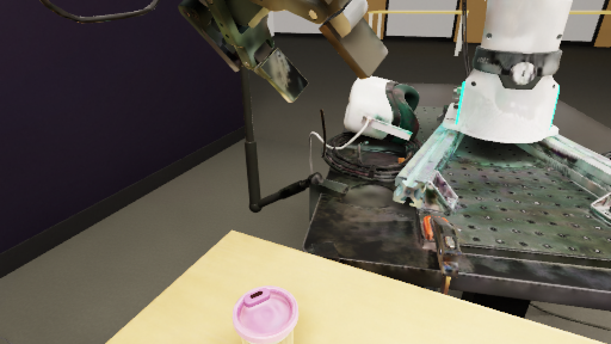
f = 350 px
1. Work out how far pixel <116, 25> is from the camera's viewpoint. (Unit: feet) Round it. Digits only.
6
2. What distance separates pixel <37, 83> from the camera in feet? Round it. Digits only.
5
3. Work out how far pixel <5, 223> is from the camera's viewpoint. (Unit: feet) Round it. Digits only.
5
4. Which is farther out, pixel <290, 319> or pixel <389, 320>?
pixel <389, 320>
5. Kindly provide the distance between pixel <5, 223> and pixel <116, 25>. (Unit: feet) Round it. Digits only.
3
